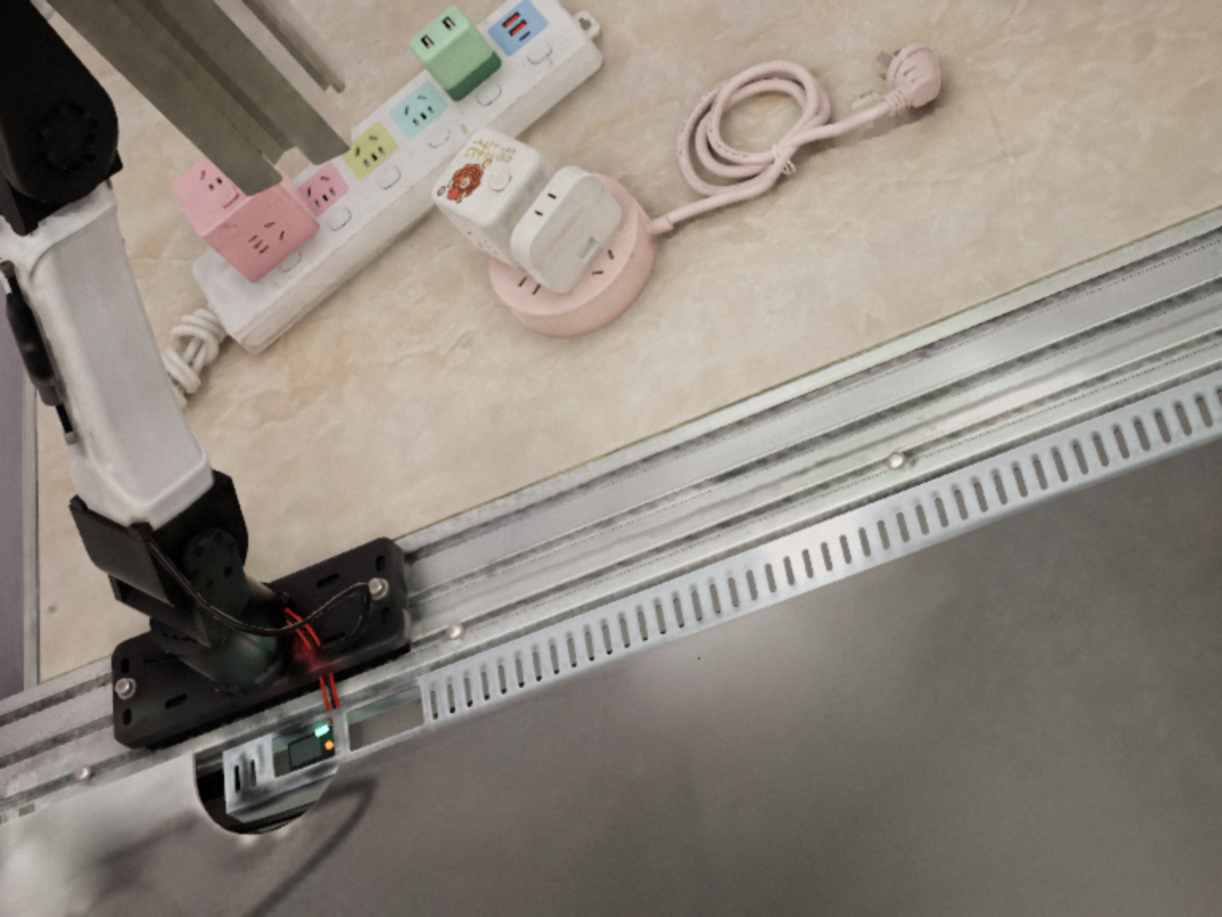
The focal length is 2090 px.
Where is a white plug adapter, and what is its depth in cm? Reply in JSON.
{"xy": [567, 252], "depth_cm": 122.3}
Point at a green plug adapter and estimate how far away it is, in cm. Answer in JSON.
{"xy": [468, 51], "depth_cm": 133.0}
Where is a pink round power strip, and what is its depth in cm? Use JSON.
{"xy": [594, 309], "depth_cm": 124.2}
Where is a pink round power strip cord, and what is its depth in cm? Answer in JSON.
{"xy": [907, 77], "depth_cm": 120.0}
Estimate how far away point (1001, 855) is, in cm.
100.0
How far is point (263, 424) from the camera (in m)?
1.35
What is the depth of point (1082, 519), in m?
1.06
